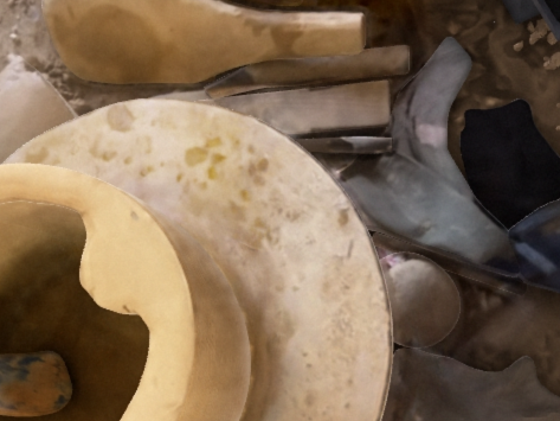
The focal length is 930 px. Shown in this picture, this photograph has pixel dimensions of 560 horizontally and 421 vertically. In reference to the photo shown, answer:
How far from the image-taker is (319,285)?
0.816 meters

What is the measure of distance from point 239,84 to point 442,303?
1.049 feet

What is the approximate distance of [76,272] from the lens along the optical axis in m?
0.833

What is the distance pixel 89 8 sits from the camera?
3.405 ft

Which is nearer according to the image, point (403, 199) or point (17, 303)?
point (17, 303)

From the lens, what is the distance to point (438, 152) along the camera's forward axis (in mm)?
989

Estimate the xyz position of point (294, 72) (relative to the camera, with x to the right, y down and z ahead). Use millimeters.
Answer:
(14, -149, 1034)

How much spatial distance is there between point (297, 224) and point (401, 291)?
0.570ft

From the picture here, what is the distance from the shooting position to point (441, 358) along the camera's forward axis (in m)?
0.950

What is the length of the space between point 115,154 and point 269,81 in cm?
22.7

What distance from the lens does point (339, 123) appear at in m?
1.007

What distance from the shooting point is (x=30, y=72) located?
3.552 feet

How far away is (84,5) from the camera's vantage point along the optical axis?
3.405 feet

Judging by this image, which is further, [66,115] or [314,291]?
[66,115]

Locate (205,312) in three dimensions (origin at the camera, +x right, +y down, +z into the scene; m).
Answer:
(-0.052, 0.071, 0.646)

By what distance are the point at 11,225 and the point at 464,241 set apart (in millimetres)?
452

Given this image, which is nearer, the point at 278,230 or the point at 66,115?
the point at 278,230
